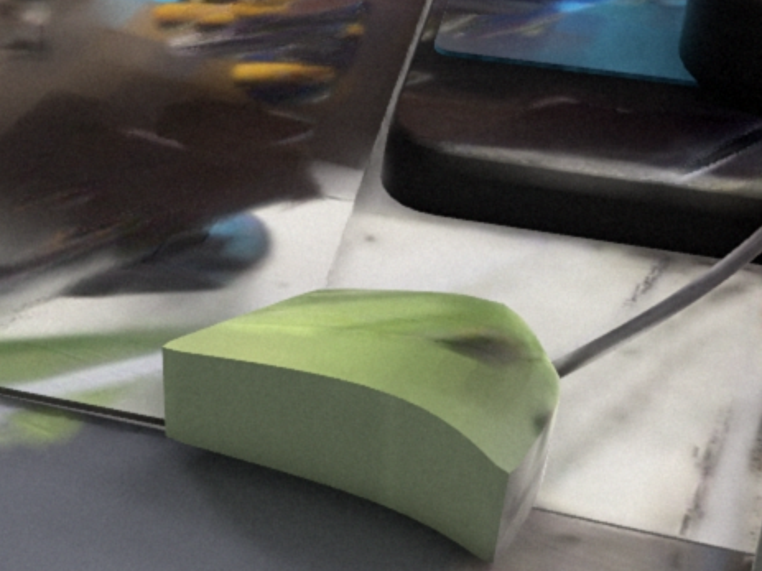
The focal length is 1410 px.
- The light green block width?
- 5.3 centimeters.
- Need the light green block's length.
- 8.7 centimeters.
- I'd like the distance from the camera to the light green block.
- 32.9 centimeters.
